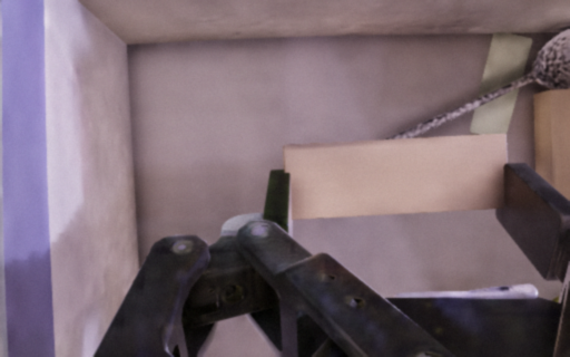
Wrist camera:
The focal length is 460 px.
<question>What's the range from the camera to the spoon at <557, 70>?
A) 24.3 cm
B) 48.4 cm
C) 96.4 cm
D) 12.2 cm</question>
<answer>A</answer>
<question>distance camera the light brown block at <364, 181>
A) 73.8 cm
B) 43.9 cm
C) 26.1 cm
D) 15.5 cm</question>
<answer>D</answer>
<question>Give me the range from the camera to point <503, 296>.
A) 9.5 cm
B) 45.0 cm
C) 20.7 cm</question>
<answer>A</answer>
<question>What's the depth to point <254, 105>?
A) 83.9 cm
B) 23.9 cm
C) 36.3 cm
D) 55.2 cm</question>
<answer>B</answer>
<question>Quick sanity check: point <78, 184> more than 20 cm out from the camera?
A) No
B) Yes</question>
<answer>A</answer>
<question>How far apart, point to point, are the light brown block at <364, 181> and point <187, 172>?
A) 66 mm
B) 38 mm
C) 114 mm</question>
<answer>C</answer>
